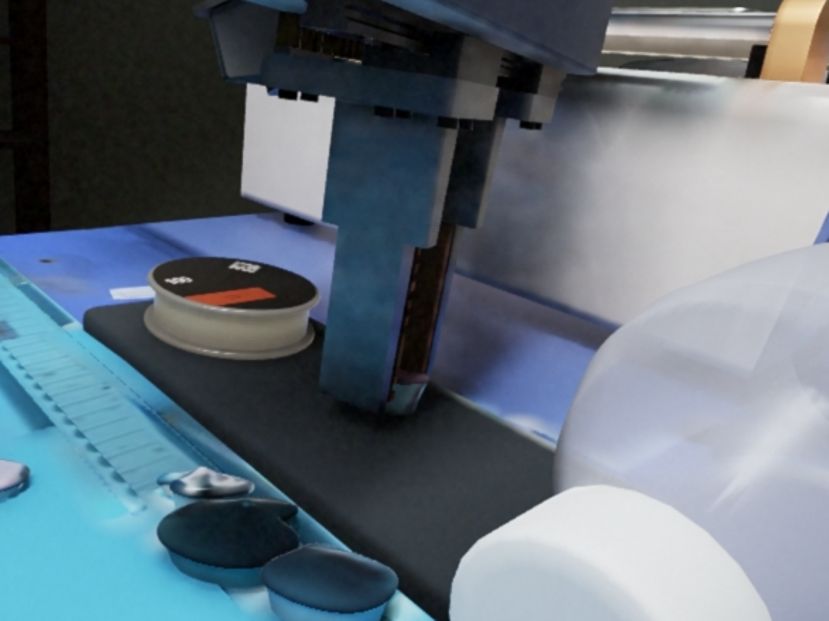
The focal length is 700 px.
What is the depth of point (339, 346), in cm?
15.3
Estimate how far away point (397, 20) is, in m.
0.099
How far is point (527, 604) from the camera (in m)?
0.071
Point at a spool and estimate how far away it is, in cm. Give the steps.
Pixel: (257, 306)
Edges: (153, 300), (307, 316)
Span in pixels = √((307 - 153)² + (316 - 300)²) = 155 px
Actual span ≈ 4.3 cm
Depth = focal length × actual span / span in pixels = 700 × 4.3 / 155 = 19.4 cm
